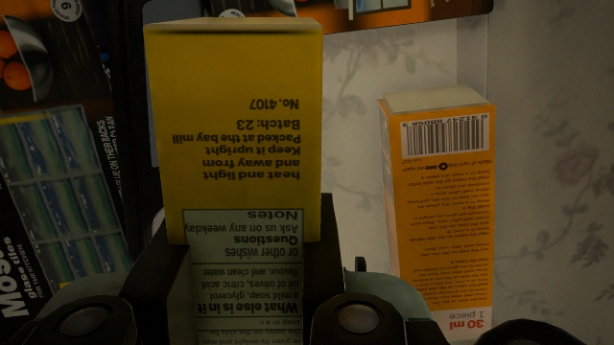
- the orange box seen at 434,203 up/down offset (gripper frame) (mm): 48 down
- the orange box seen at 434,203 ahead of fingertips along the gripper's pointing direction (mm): 112
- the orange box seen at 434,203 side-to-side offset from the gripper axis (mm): 73 to the right
